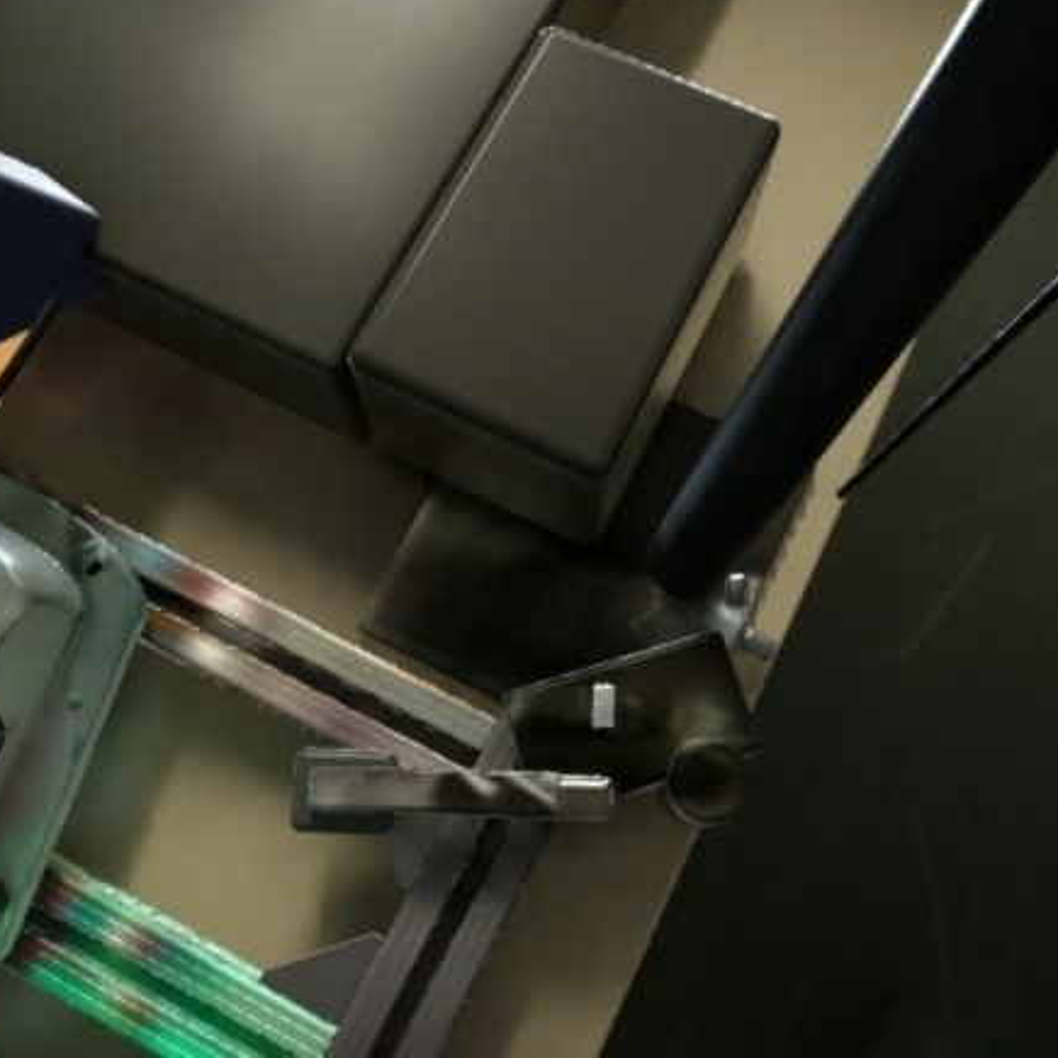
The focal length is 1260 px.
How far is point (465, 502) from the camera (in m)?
0.568
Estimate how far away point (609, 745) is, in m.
0.485
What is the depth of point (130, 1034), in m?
0.470
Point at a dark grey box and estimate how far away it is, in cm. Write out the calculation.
Position in the image: (580, 261)
Edge pixels: (454, 483), (661, 70)
Span in the image = sqrt((661 - 454)^2 + (483 - 70)^2) = 462 px
True span: about 19.3 cm
Depth = focal length * true span / span in the image = 1260 * 19.3 / 462 = 52.6 cm
